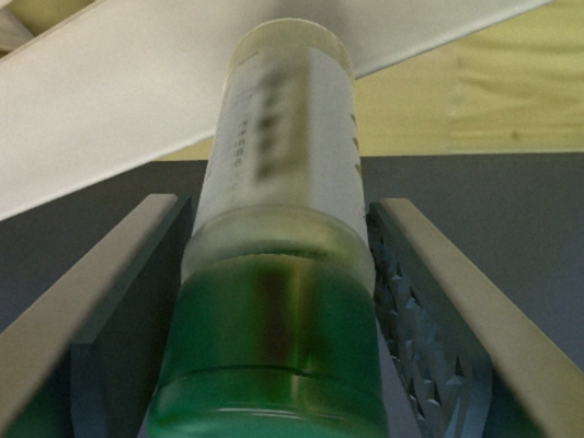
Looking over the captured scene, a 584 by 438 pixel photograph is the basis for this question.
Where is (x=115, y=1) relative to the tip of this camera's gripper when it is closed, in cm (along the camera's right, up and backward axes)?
(-5.1, 7.1, -4.1)

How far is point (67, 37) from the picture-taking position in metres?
0.146

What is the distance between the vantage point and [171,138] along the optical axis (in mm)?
178

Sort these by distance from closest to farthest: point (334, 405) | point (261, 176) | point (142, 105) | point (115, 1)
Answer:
point (334, 405) < point (261, 176) < point (115, 1) < point (142, 105)

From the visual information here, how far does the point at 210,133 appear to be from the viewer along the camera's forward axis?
17.6cm

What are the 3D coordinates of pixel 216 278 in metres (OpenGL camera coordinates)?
(-0.011, -0.009, -0.066)

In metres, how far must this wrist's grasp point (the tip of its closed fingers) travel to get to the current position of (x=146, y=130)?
0.104

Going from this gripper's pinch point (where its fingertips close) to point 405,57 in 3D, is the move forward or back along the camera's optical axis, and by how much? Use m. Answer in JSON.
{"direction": "forward", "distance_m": 0.054}

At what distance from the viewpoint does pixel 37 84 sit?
0.160m

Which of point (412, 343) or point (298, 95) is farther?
point (298, 95)

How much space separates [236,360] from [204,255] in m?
0.021

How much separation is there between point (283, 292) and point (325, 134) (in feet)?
0.126

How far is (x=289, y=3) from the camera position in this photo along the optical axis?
136 millimetres

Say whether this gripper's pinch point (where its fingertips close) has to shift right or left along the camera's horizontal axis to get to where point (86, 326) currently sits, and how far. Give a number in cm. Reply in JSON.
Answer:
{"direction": "left", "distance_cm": 1.8}

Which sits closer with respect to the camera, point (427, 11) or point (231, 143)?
point (231, 143)

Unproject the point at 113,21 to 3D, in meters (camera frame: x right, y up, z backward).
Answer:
(-0.056, 0.062, -0.141)

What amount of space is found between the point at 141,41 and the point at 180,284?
0.099 meters

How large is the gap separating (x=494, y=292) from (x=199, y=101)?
13.4 centimetres

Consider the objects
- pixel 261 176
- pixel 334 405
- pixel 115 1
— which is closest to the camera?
pixel 334 405

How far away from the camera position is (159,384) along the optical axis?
0.063m

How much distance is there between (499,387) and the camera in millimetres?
43

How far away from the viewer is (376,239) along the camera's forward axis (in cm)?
8.2

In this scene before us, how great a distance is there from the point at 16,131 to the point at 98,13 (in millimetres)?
69

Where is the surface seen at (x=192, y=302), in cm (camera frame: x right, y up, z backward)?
(-1.5, -1.2, -6.7)

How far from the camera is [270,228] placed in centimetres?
7.0

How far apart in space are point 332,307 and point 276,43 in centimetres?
7.1

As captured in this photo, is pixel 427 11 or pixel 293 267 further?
pixel 427 11
